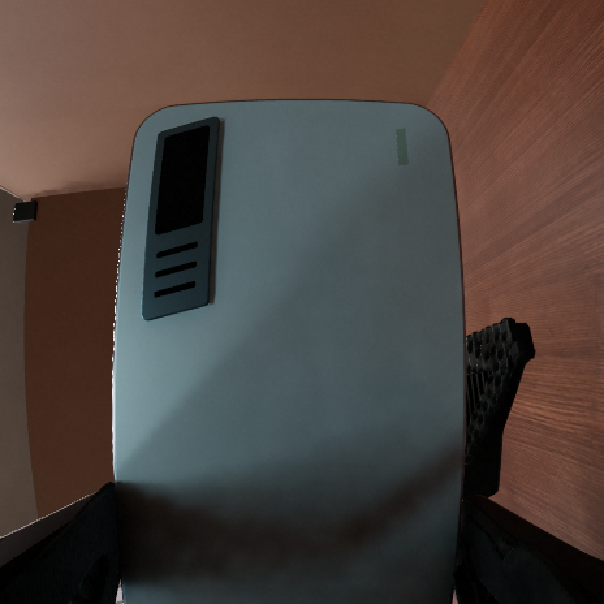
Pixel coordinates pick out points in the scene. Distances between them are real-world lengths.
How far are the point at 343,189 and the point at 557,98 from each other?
0.267 meters

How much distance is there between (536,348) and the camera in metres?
0.307

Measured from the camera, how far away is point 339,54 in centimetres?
47.2

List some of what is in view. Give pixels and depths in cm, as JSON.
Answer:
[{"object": "phone", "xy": [245, 531], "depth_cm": 7.9}]

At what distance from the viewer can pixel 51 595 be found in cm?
5.0

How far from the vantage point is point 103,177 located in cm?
81.2

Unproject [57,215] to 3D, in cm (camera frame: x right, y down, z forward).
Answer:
(-52.1, -19.3, 86.3)

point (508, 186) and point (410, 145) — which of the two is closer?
point (410, 145)

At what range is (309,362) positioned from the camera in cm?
8.5

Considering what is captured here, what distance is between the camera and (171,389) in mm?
84

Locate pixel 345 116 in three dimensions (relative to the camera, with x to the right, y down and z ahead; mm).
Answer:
(10, -41, 93)

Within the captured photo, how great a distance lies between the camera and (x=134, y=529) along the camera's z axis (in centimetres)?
7.9

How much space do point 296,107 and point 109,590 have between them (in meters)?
0.109

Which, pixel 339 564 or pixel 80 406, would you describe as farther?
pixel 80 406

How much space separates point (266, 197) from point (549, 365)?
277mm

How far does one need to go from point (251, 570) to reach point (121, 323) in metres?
0.056

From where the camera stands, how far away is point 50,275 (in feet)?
2.798

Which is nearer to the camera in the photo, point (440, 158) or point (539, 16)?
point (440, 158)
